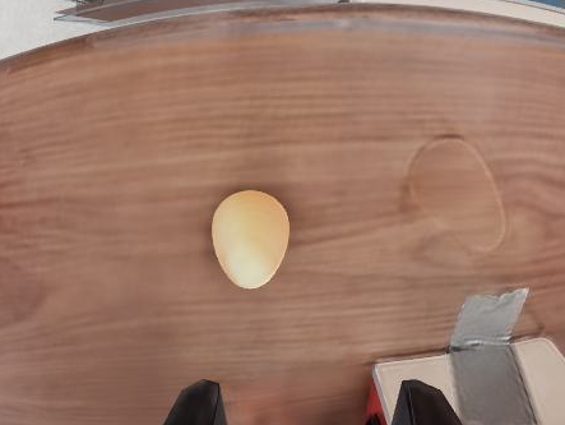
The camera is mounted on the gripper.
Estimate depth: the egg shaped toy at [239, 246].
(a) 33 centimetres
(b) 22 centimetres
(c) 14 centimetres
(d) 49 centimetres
c

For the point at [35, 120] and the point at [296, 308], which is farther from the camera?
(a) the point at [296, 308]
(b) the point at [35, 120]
a

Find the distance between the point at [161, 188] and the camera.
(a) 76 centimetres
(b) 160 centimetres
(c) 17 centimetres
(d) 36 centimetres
c

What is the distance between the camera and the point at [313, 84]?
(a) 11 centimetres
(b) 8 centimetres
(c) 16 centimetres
c

